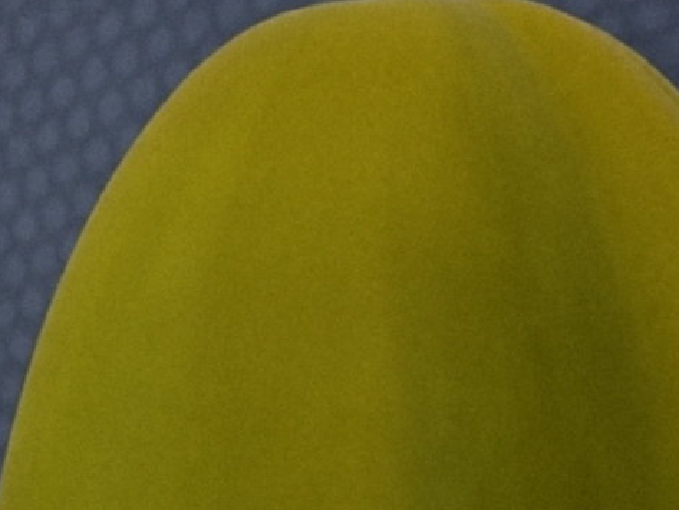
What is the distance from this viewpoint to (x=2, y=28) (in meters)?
0.180

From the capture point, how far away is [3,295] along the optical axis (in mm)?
183

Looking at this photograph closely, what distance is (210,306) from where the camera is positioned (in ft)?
0.238

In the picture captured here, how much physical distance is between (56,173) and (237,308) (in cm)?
11.1

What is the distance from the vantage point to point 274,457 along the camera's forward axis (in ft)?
0.228

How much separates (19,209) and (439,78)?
0.114 metres

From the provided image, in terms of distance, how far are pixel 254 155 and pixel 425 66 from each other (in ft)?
0.039

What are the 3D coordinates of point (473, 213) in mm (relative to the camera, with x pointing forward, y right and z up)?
(74, 7, 2)

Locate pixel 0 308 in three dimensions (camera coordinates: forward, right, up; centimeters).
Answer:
(18.4, -4.9, -0.8)

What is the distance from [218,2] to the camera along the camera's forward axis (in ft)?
0.555

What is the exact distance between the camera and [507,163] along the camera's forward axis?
76mm

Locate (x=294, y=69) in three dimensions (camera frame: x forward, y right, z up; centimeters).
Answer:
(8.0, -0.3, 1.1)

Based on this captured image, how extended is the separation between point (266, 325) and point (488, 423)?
0.013 m

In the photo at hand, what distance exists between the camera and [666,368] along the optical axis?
0.078 metres

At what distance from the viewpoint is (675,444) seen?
0.251 feet

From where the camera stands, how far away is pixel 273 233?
0.074 m
